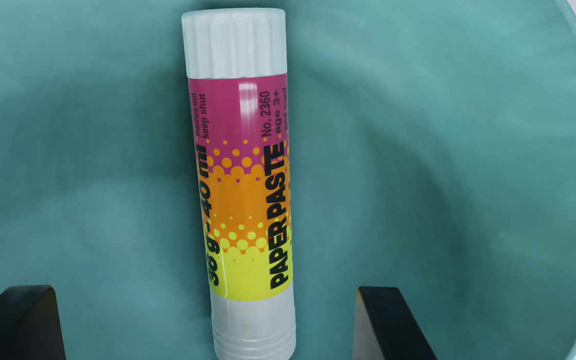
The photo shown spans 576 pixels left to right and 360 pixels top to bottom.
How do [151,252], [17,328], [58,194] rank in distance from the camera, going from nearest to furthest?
[17,328]
[58,194]
[151,252]

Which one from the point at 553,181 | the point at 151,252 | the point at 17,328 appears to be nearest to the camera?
the point at 17,328

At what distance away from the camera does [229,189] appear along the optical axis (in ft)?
0.391

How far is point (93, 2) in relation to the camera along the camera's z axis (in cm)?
11.1

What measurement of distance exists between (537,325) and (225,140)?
0.098 m

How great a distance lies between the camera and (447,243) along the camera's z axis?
0.481 ft

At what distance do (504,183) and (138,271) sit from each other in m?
0.131

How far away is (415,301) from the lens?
0.153 meters

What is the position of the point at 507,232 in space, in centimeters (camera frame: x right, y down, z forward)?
(6.5, 1.6, 12.7)

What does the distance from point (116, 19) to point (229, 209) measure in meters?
0.065

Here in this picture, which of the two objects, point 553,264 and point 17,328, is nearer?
point 17,328

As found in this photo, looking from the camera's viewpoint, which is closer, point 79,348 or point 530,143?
point 530,143

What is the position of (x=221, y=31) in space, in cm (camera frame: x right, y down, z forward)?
(-1.7, -3.8, 10.6)

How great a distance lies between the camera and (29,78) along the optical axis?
115 mm

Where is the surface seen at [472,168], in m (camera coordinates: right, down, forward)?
(0.058, -0.004, 0.134)

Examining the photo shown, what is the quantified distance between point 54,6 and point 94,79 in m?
0.030

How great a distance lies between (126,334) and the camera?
15.3 centimetres

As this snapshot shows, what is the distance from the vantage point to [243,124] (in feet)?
0.371

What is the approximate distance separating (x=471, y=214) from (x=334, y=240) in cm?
5.0

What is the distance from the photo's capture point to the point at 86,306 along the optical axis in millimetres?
147

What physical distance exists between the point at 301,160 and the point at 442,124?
0.161 feet

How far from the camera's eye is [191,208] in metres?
0.158

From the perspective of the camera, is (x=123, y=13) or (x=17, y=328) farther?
(x=123, y=13)
